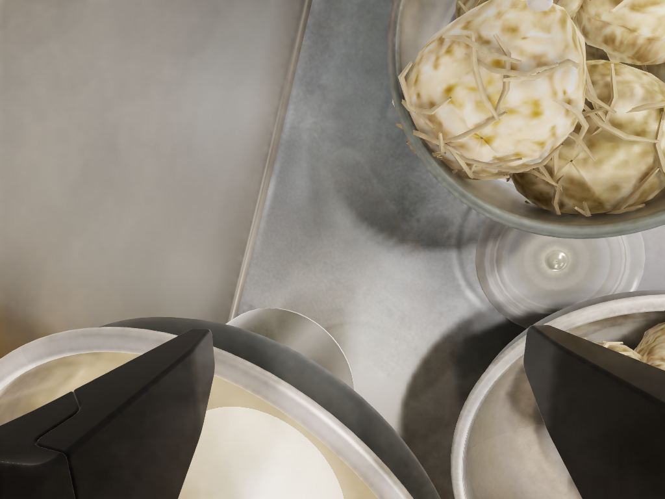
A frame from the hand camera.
### Of the spot at (181, 21) and the spot at (615, 451), which lies nearer to the camera?
[A] the spot at (615, 451)
[B] the spot at (181, 21)
A

### From the camera, how far is the spot at (645, 165)?
[A] 0.382 m
[B] 0.226 m
B

### Taking the spot at (57, 448) as the closer one, how much farther is the spot at (618, 281)?
[A] 0.198 m
[B] 0.293 m
B

### does the spot at (558, 494) exceed 0.81 m in distance from the camera
[A] Yes
[B] No
B

### What's the as-the-crow-flies distance from the spot at (208, 86) to the spot at (558, 494)?
[A] 0.373 m
[B] 0.090 m
[C] 0.232 m
[D] 0.144 m
A

### Along the viewing direction, how far away is the spot at (208, 86)?
[A] 0.559 m
[B] 0.309 m
[C] 1.011 m
B

